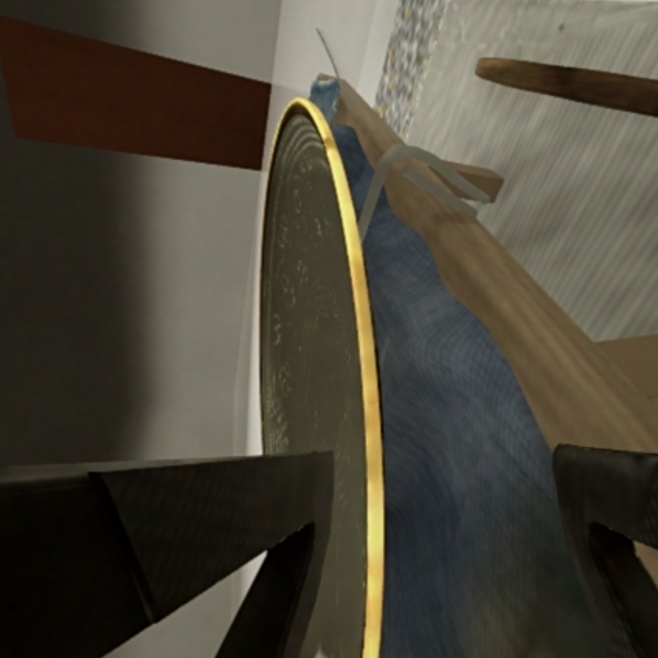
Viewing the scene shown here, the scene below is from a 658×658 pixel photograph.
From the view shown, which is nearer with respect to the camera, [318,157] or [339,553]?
[318,157]

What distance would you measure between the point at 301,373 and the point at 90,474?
317mm

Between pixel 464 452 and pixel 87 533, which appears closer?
pixel 87 533

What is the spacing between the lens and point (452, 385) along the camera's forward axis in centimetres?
15.5

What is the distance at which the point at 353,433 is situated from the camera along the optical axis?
21.1cm

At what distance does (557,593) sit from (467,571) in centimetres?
3.8

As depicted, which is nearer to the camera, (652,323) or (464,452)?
(464,452)

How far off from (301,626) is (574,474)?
4.8cm

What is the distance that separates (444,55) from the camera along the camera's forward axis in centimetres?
52.0

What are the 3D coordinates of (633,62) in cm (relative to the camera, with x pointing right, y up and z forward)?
(29.7, 25.6, 22.5)

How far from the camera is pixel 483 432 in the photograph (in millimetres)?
146

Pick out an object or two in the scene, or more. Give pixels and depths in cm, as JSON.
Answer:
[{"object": "brown wooden bar", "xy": [574, 87], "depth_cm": 26.0}, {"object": "large gold rimmed tray", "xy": [312, 277], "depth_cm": 29.0}]

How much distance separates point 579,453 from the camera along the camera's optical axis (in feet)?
0.194

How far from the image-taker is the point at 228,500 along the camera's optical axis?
0.043m

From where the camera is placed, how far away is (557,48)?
0.299 m

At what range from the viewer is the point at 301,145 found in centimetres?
23.4

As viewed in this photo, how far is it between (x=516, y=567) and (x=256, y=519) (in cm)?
12.7

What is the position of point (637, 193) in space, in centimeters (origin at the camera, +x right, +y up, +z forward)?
(29.6, 12.5, 25.3)
